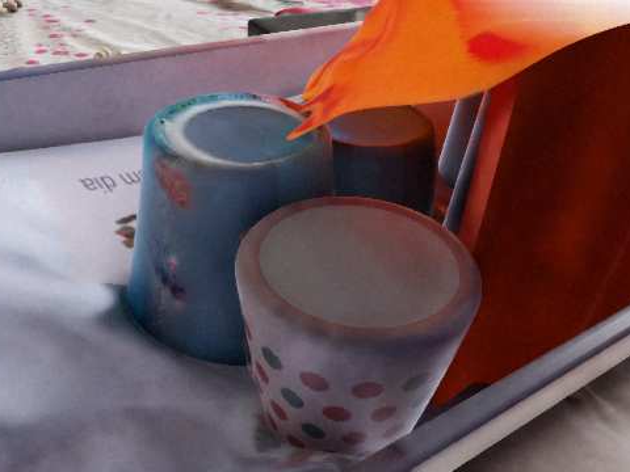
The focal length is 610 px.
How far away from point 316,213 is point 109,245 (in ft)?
0.419

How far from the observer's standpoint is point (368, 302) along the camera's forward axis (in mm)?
153

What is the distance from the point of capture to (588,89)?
0.147 m

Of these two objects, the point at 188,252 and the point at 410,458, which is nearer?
the point at 410,458

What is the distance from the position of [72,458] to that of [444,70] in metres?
0.152

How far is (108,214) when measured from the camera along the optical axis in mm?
292

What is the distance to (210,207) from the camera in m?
0.190

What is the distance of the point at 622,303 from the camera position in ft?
0.699

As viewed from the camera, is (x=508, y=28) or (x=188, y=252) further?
(x=188, y=252)

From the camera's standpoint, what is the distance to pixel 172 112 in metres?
0.217

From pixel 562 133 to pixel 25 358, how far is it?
0.584 ft

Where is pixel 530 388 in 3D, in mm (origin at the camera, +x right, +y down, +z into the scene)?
(56, 40, 159)

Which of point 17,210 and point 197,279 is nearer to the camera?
point 197,279

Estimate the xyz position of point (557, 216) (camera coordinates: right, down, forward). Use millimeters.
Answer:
(68, -5, 172)

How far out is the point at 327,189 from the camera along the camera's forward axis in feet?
0.690

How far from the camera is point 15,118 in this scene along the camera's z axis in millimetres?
316

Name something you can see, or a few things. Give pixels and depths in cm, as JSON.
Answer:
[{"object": "polka dot cup", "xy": [378, 345], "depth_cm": 14.1}]
